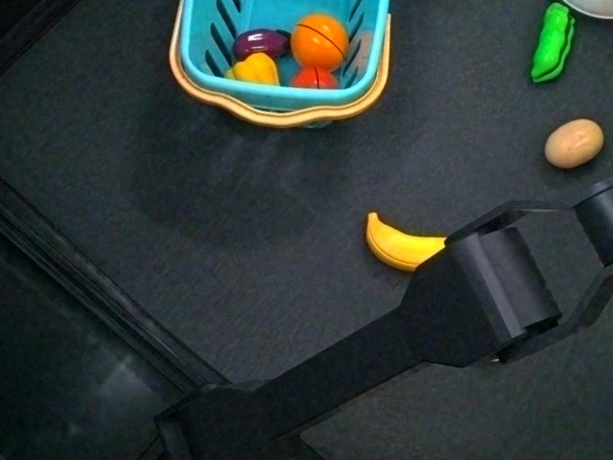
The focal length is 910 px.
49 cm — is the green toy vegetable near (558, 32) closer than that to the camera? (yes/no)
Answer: No.
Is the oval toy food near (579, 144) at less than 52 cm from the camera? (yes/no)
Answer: No.
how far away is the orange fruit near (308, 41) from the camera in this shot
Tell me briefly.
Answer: It's about 88.2 cm away.
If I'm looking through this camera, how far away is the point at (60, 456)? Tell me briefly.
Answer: About 81.2 cm from the camera.
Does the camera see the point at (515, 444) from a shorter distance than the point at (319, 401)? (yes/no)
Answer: No.
